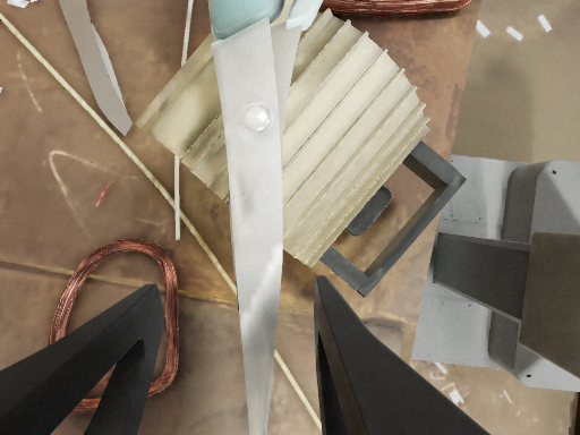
Where along the depth axis is the loose copper wire coil near (155, 248), counting from the camera?
A) 55.3 cm
B) 29.3 cm
B
More than 36 cm between the camera and the finned stator housing near (334, 163)?
A) Yes
B) No
B
Guess how far the dark grey scissors near (105, 96) is from the lens.
A) 13.3 cm
B) 29.4 cm
C) 43.6 cm
D) 19.8 cm
B
What's the depth of the thin pale yellow rod near (135, 159) in this frame?
A) 29.6 cm
B) 226.6 cm
C) 58.4 cm
D) 115.0 cm
A
Along the viewing direction, how far away is point (415, 322)?
A) 56.6 cm
B) 8.9 cm
C) 16.4 cm
D) 30.5 cm
D
Report the depth value at point (284, 424).
A) 293.2 cm
B) 138.0 cm
C) 30.6 cm
D) 65.0 cm
C
Could you estimate how much farther point (361, 178) is from the camera than point (266, 198)?
A) 23.4 cm
B) 13.3 cm
C) 7.6 cm
C
